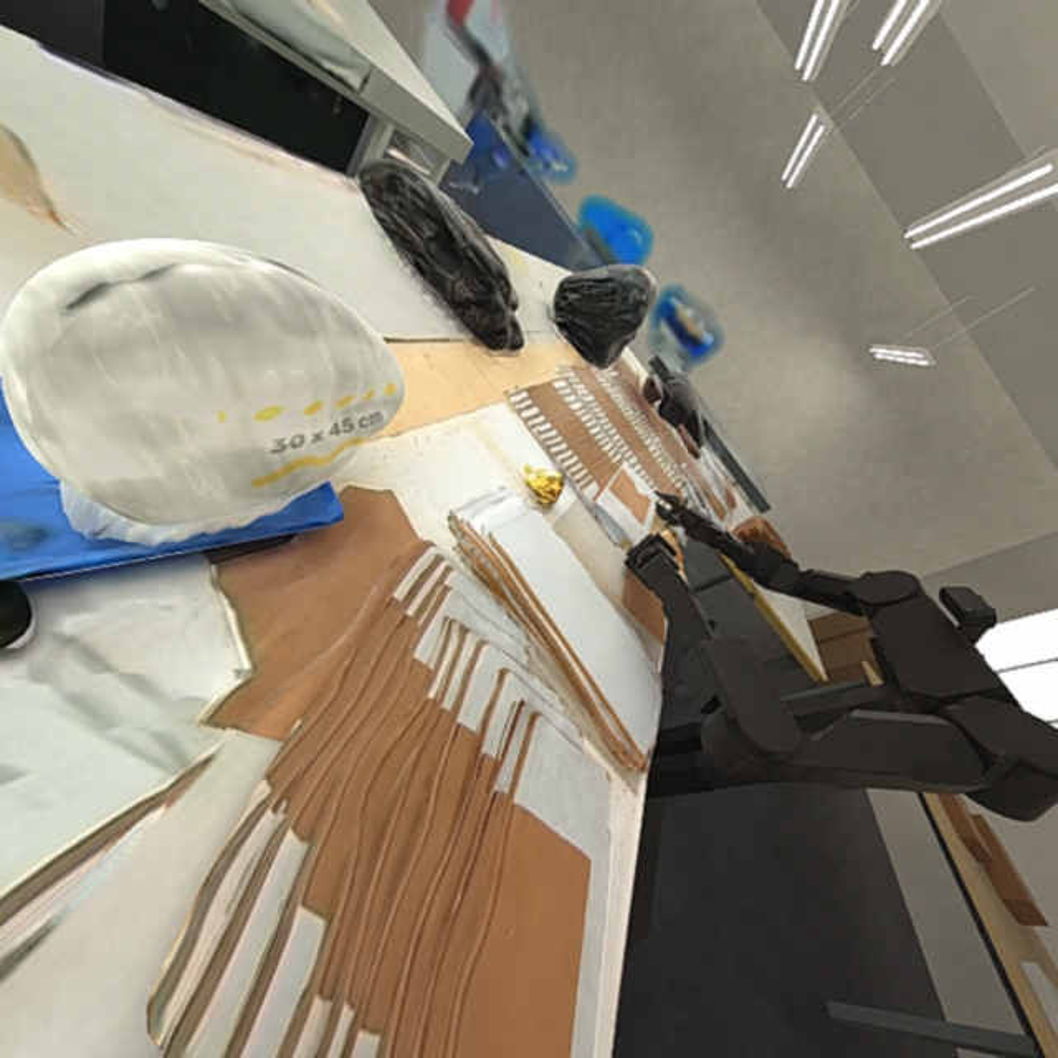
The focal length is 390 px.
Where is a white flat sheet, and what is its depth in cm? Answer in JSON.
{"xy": [635, 526], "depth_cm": 100.1}
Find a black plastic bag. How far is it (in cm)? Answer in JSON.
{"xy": [422, 235], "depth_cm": 86.9}
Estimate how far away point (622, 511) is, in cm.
99.6
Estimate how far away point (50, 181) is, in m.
0.427
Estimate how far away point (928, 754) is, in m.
0.518
